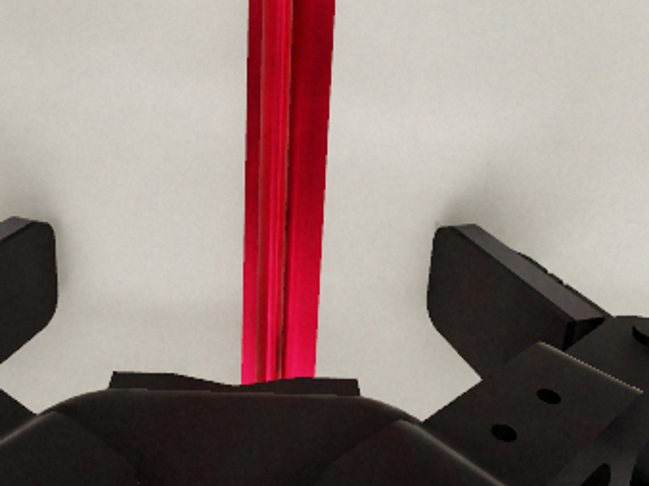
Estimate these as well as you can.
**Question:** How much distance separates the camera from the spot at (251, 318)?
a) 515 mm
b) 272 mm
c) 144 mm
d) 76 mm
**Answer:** c

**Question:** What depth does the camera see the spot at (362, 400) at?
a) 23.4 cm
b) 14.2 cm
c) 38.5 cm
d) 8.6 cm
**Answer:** d

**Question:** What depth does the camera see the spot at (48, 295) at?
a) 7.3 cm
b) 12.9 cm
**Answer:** b

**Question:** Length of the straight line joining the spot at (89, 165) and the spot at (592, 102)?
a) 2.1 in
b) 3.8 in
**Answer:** b

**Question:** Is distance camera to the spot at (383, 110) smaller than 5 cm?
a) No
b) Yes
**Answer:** a

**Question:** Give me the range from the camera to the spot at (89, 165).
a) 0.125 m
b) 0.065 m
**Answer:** a

